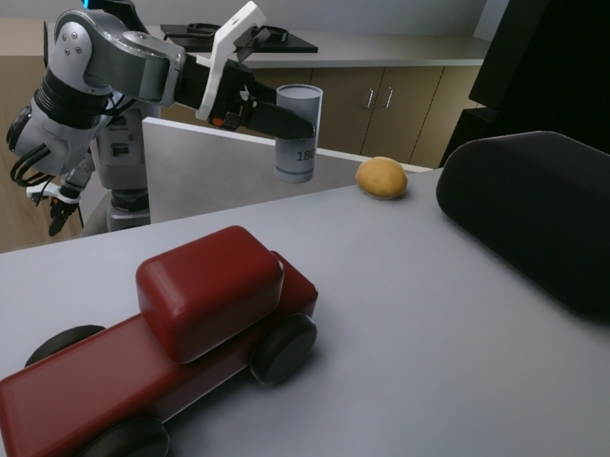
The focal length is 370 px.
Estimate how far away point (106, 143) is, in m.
0.683
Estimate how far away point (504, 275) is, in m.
0.332
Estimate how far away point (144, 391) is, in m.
0.165
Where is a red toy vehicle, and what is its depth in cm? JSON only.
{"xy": [108, 412], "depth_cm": 15.6}
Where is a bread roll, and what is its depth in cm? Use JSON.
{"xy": [384, 171], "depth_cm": 40.2}
